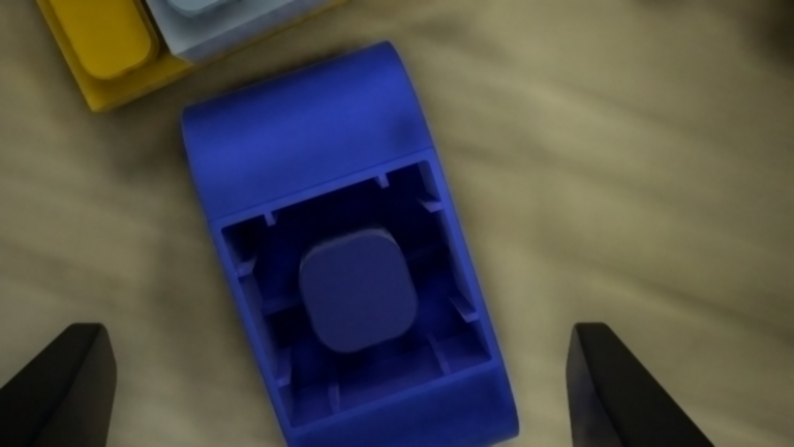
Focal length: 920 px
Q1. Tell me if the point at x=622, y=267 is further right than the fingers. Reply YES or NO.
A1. YES.

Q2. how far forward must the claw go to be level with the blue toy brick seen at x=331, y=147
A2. 1.6 centimetres forward.

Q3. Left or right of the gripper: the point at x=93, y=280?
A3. Left, that's it.

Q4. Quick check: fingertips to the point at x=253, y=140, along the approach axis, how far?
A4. 1.8 centimetres or so.

